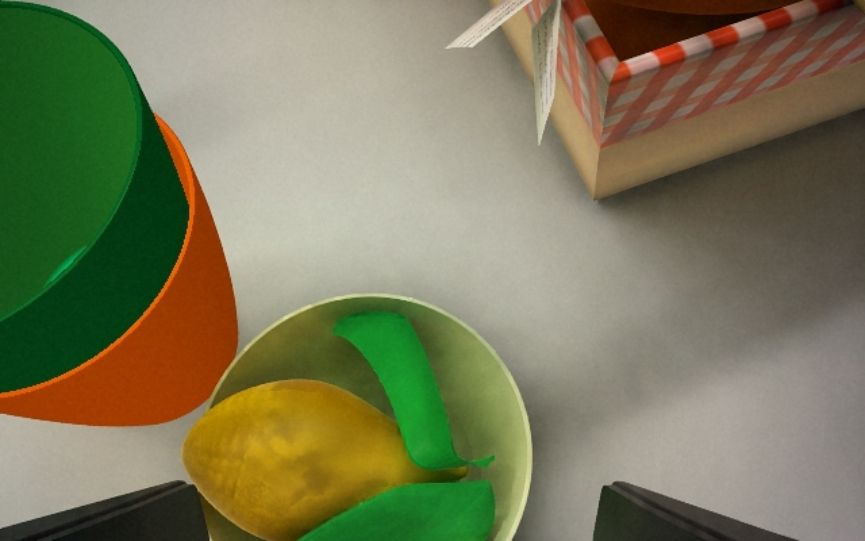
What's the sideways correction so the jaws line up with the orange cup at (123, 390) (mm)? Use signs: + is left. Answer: 65
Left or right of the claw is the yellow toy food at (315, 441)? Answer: left
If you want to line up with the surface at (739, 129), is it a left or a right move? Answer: right
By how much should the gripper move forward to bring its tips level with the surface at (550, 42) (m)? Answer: 0.075
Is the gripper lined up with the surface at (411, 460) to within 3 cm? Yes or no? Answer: no
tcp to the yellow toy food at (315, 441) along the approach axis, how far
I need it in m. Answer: 0.053
